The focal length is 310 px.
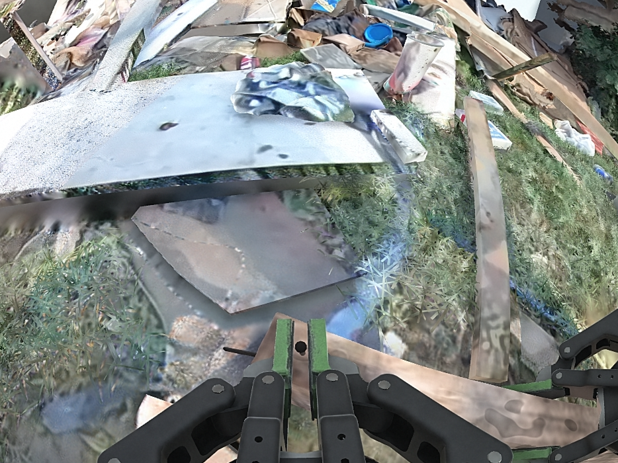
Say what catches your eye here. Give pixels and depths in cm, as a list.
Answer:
- tan sheet (276, 2): 56.7 cm
- white cup (427, 47): 35.3 cm
- long wooden plank (487, 350): 21.3 cm
- brown board scrap (220, 256): 26.0 cm

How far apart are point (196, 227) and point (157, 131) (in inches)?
4.75

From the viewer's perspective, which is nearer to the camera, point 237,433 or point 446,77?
point 237,433

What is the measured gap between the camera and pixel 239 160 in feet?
0.881

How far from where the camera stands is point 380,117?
0.317 metres

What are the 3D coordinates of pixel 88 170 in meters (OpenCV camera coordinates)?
(-0.218, -0.061, 0.252)

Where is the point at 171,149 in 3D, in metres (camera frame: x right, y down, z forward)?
(-0.133, -0.080, 0.277)

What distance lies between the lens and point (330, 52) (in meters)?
0.477

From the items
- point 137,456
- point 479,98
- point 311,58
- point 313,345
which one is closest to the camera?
point 137,456

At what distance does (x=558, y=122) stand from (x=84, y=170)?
93.7 cm

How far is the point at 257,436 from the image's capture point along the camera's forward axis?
7.8cm

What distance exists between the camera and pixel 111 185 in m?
0.245

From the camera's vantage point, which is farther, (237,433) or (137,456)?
(237,433)

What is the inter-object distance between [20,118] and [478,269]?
650 mm

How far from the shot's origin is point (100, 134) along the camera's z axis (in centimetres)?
29.1

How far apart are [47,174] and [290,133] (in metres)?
0.266

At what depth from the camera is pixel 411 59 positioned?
37.5 cm

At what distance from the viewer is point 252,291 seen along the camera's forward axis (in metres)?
0.244
